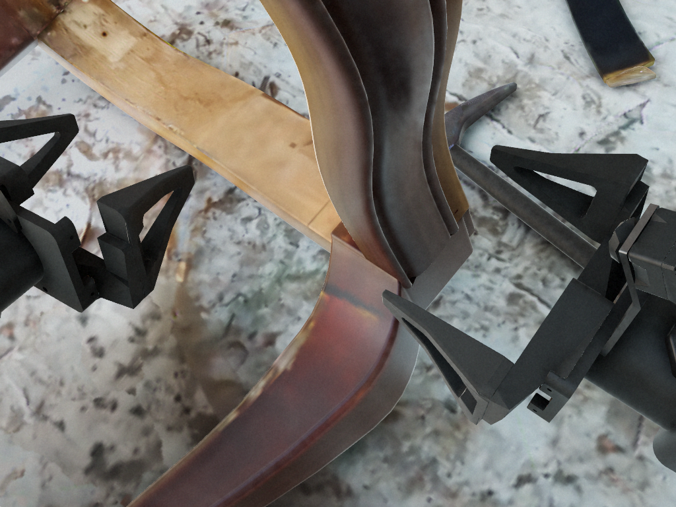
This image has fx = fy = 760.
Between the black strap at (620, 55) and the spot at (441, 55), the one that lies farther from the camera is the black strap at (620, 55).
Ranking the spot at (371, 123) and the hammer at (490, 182) by depth, the farther comes out as the hammer at (490, 182).
As far as I can tell, the spot at (414, 401) is 49.7 centimeters from the camera.
